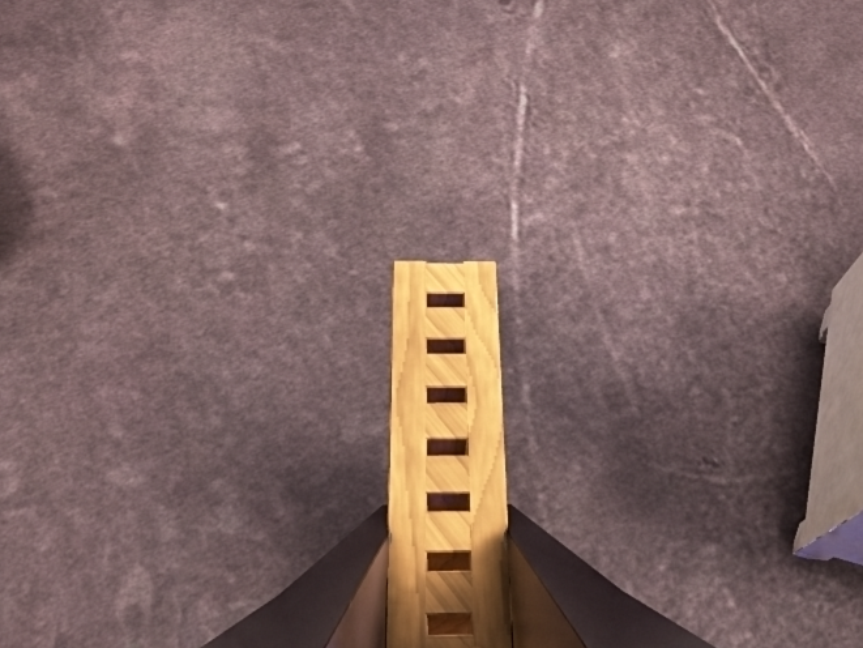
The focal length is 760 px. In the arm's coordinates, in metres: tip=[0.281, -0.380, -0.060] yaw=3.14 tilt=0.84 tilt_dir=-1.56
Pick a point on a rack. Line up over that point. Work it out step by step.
Rack: pixel (451, 315)
Where the gripper would land: (447, 579)
Offset right in the picture ≈ 0.002 m
Offset up in the picture ≈ 0.039 m
Picture right, in the arm's axes = (cos(yaw), sin(yaw)) = (cos(3.14), sin(3.14)) = (-1.000, 0.002)
Picture up, in the arm's axes = (-sin(yaw), cos(yaw)) = (-0.002, -1.000)
Move = offset right × picture right + offset up × picture up = 0.002 × (-1.000, 0.002) + 0.039 × (-0.002, -1.000) = (-0.002, -0.039) m
New position = tip + move = (0.281, -0.380) + (-0.002, -0.039) = (0.279, -0.419) m
Distance to move = √((-0.002)² + (-0.039)²) = 0.039 m
Lined up to begin with (within 0.02 m)? 0.039 ≥ 0.02, so no
